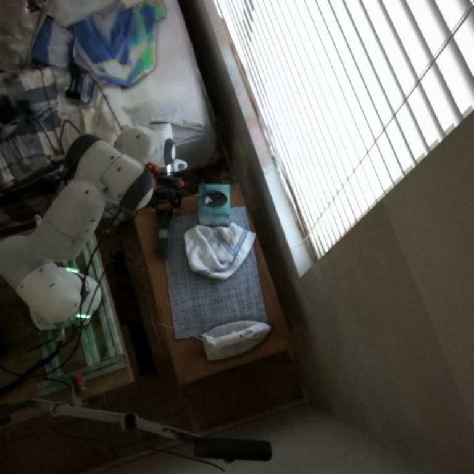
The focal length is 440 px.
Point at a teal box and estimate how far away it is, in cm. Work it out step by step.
Position in the image: (219, 207)
Edges: (198, 204), (229, 204)
Span in pixels = 229 − 198 = 31 px
Real span ≈ 10.7 cm
Distance from the camera = focal length × real span ÷ span in pixels = 440 × 10.7 ÷ 31 = 151.9 cm
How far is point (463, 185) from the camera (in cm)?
50.8
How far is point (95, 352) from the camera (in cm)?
137.6
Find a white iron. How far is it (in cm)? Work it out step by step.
Position in the image: (227, 339)
Edges: (203, 347), (272, 327)
Span in pixels = √((272 − 203)² + (347 − 327)²) = 72 px
Real span ≈ 24.6 cm
Distance from the camera = focal length × real span ÷ span in pixels = 440 × 24.6 ÷ 72 = 150.3 cm
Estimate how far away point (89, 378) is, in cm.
135.6
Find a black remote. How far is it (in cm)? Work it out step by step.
Position in the image: (166, 234)
Edges: (162, 258), (165, 209)
Span in pixels = √((165 − 162)² + (258 − 209)²) = 49 px
Real span ≈ 18.6 cm
Distance from the camera = focal length × real span ÷ span in pixels = 440 × 18.6 ÷ 49 = 167.0 cm
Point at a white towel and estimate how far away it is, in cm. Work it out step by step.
Position in the image: (213, 247)
Edges: (187, 254), (250, 248)
Span in pixels = √((250 − 187)² + (254 − 248)²) = 63 px
Real span ≈ 23.4 cm
Distance from the camera = focal length × real span ÷ span in pixels = 440 × 23.4 ÷ 63 = 163.4 cm
